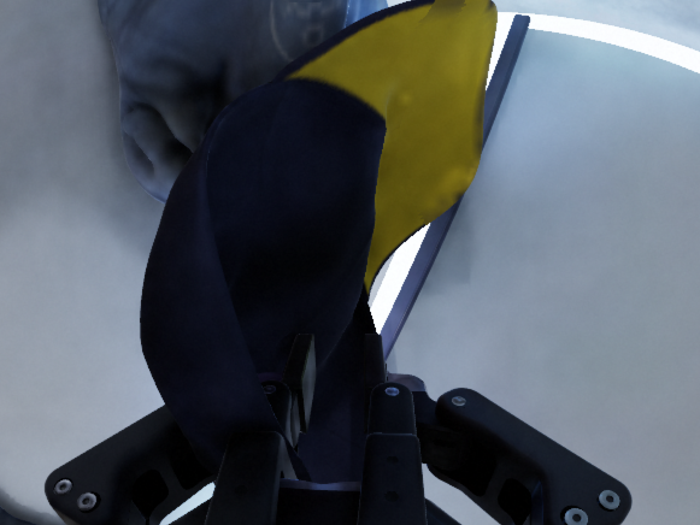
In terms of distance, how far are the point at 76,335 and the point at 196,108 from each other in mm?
138

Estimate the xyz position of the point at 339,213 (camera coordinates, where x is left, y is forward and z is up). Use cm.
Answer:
(0.4, 12.7, 1.9)

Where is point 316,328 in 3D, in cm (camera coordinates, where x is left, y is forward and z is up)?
(1.7, 15.8, -3.2)

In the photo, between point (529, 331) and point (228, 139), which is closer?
point (228, 139)

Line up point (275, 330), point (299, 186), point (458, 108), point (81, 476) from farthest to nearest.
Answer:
point (458, 108)
point (275, 330)
point (299, 186)
point (81, 476)

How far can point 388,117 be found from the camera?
5.75 inches

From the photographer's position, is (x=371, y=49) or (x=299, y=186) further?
(x=299, y=186)

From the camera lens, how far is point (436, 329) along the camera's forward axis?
24.5 centimetres

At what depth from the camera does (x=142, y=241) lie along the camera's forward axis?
0.148 meters

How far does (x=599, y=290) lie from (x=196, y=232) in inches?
8.72

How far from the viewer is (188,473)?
0.247 feet

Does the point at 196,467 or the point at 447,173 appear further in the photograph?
the point at 447,173

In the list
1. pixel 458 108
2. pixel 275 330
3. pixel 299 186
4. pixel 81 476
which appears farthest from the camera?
pixel 458 108

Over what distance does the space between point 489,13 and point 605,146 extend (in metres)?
0.142

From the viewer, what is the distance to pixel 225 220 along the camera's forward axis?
91mm

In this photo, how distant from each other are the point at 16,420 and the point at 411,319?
0.991 feet

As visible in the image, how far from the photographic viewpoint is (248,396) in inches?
2.35

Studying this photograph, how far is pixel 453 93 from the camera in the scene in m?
0.154

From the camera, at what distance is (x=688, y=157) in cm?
13.0

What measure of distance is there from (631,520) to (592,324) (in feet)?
0.484

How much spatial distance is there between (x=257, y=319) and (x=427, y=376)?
0.542 ft

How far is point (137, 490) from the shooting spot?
2.46 inches

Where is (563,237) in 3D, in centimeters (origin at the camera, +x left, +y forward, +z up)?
(-14.4, 19.1, 1.9)
